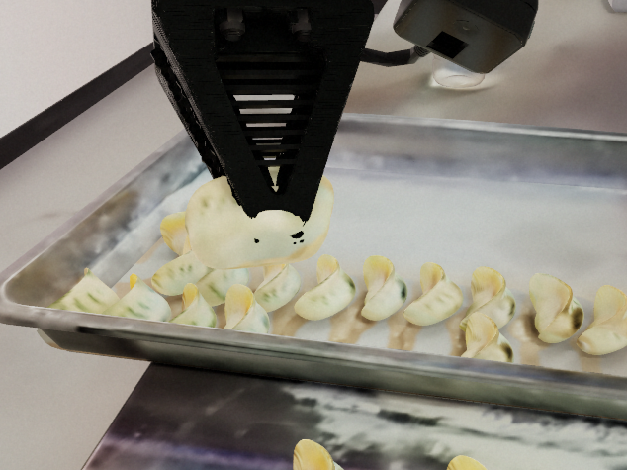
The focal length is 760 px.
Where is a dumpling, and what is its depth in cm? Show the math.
Pixel: (222, 244)
Endpoints: (185, 223), (330, 222)
Apparent size = sqrt((330 - 185)^2 + (223 - 222)^2) = 145 px
True size ≈ 4.9 cm
Depth = focal length * true size / apparent size = 760 * 4.9 / 145 = 25.7 cm
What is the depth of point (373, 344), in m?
0.465
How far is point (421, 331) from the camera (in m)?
0.476
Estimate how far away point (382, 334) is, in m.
0.474
